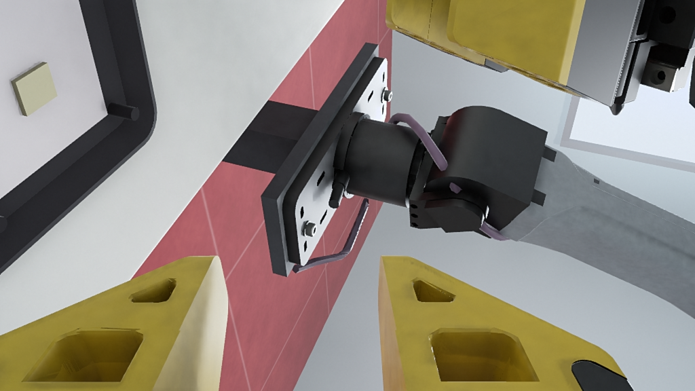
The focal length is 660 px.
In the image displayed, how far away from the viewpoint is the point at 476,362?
88mm

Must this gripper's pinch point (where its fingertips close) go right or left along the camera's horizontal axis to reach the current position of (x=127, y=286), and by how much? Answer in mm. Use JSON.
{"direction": "left", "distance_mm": 23}

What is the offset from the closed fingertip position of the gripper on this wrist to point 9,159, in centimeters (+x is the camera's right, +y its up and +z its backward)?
(-9.8, 2.5, -9.8)

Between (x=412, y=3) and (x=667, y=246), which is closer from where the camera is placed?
(x=412, y=3)

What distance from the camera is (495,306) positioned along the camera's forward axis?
0.287ft

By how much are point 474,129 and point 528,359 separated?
40.1 centimetres

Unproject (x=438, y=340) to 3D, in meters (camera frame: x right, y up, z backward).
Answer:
(0.012, -0.019, -0.084)

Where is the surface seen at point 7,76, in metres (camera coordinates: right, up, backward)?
(-0.102, 0.036, -0.197)

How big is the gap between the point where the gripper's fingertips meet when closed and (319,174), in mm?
369

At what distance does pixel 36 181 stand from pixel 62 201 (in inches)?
0.49

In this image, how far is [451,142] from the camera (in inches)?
18.48

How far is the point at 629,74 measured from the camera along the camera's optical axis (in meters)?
0.237

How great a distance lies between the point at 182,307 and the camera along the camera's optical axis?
0.287 ft

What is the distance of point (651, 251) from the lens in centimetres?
46.1

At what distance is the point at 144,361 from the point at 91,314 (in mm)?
14

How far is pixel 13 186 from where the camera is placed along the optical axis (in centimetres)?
20.9

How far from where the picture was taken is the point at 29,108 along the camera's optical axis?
206mm

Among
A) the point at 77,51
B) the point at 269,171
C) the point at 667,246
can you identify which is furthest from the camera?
the point at 269,171

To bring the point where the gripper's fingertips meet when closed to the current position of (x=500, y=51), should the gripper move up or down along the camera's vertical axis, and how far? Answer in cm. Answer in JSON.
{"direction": "up", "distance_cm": 5.7}

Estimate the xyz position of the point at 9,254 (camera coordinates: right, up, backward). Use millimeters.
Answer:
(-108, -19, -210)

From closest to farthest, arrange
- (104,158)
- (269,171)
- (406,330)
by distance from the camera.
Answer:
(406,330) < (104,158) < (269,171)

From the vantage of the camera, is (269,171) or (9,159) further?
(269,171)

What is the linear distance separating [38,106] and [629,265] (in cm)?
41.3

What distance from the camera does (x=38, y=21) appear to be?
0.203 metres

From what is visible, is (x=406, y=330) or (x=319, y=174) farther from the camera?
(x=319, y=174)

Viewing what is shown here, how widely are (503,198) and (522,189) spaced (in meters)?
0.014

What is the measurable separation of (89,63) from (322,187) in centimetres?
27.1
